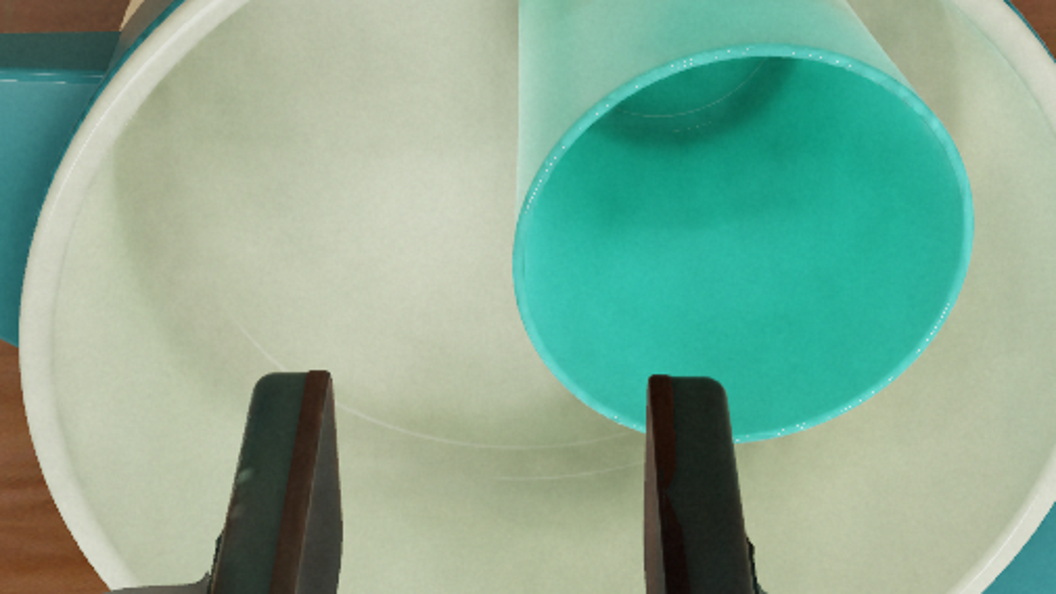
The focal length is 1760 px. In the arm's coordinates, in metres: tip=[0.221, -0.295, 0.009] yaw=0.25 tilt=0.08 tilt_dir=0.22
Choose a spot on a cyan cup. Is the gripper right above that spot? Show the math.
Cyan cup: at (670, 130)
Going straight down, the gripper lands at: (450, 51)
Error right in the picture ~ 0.029 m
Error up in the picture ~ -0.012 m
Picture right, in the arm's axes = (cos(yaw), sin(yaw)) = (cos(0.25), sin(0.25)) = (0.969, 0.247)
Picture up, in the arm's axes = (-sin(yaw), cos(yaw)) = (-0.247, 0.969)
Move = error right * picture right + error up * picture up = 0.029 * (0.969, 0.247) + (-0.012) * (-0.247, 0.969) = (0.031, -0.004) m
Goal = tip + move = (0.221, -0.295) + (0.031, -0.004) = (0.252, -0.299) m
Length of the move = sqrt(0.031**2 + (-0.004)**2) = 0.031 m
Lined up (within 0.02 m)? 0.031 >= 0.02, so no
